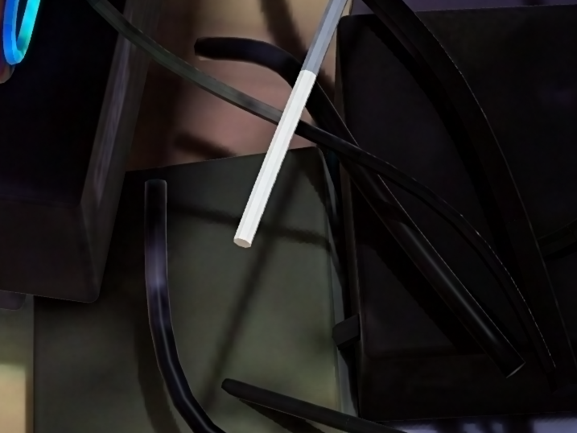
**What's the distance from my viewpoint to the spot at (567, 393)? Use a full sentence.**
The image puts the spot at (567, 393) at a depth of 60.1 centimetres.

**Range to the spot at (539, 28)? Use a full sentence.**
From where the picture was taken, the spot at (539, 28) is about 65.6 centimetres away.

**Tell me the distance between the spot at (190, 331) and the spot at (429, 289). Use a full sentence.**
The spot at (190, 331) and the spot at (429, 289) sit about 6.8 centimetres from each other.

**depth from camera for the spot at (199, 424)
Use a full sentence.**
In this image, the depth of the spot at (199, 424) is roughly 58.6 centimetres.

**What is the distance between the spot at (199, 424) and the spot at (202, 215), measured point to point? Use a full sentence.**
The segment joining the spot at (199, 424) and the spot at (202, 215) has a length of 8.2 centimetres.

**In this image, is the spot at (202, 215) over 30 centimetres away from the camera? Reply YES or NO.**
YES.

